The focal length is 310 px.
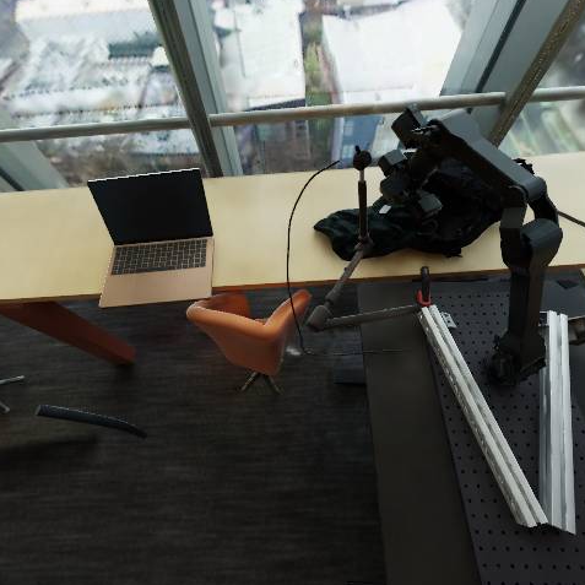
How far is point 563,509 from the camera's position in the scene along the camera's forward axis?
618mm

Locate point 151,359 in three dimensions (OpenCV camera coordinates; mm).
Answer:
(-730, 346, 1591)

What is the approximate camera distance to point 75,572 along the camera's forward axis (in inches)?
47.88

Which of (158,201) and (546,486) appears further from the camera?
(158,201)

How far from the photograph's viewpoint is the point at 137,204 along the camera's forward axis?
91.3 centimetres

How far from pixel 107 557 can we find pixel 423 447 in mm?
1354

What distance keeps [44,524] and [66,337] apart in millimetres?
810

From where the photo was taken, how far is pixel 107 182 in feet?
2.851

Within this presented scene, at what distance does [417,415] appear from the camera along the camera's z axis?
0.738m

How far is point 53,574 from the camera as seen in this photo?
121.4 cm

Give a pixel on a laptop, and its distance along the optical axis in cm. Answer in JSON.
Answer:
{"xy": [161, 210], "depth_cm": 92.8}

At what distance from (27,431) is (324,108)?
1.902 meters

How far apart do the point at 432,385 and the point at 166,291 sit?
2.484ft

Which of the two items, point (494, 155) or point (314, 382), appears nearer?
point (494, 155)

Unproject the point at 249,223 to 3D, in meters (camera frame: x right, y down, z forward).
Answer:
(-0.144, -0.229, 1.023)

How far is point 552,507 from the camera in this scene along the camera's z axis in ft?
2.009

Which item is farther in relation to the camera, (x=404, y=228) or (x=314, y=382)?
(x=314, y=382)

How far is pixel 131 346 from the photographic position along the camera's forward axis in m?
1.627
